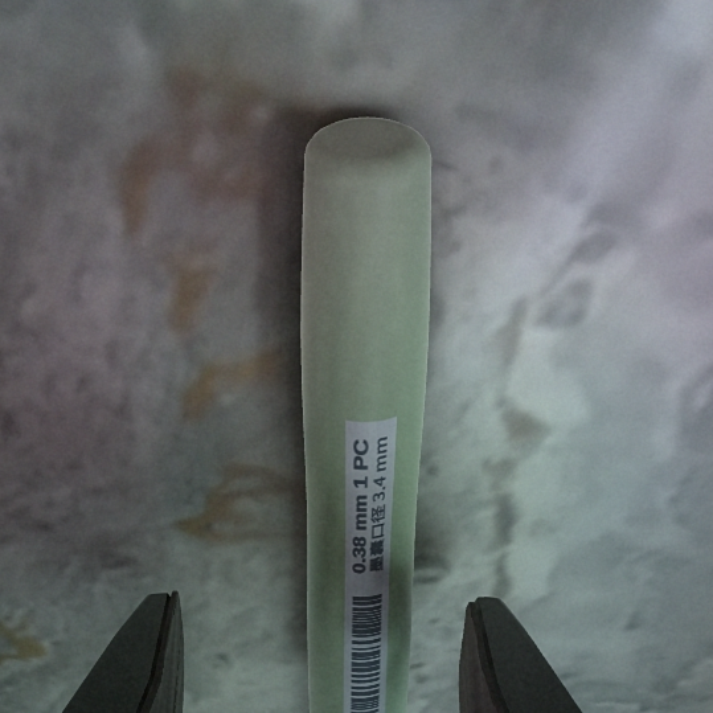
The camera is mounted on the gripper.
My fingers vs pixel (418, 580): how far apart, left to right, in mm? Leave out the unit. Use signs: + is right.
12
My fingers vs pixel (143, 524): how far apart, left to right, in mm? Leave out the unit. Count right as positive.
-20
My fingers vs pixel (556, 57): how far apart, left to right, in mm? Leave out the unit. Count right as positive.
19
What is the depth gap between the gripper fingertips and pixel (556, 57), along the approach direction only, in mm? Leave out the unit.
5
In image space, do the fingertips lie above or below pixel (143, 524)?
below
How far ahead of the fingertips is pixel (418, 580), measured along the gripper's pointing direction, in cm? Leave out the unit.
1
